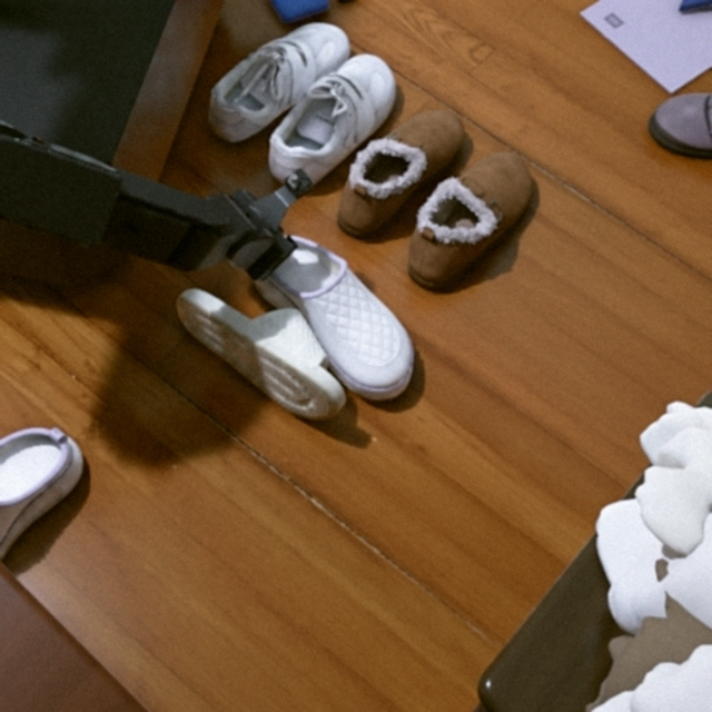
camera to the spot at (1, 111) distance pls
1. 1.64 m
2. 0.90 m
1.

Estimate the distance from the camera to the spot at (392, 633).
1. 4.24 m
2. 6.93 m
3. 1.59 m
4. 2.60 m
3.

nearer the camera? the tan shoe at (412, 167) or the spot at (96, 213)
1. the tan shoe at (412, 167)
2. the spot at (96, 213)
2.

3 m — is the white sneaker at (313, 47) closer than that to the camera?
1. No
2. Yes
2.

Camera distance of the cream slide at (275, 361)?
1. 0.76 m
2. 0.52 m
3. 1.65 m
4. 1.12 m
3.

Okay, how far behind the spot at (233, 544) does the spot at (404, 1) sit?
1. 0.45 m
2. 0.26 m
1.

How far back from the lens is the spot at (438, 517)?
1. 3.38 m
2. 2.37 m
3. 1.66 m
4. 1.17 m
3.

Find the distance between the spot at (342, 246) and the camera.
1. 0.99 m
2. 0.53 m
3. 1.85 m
3.

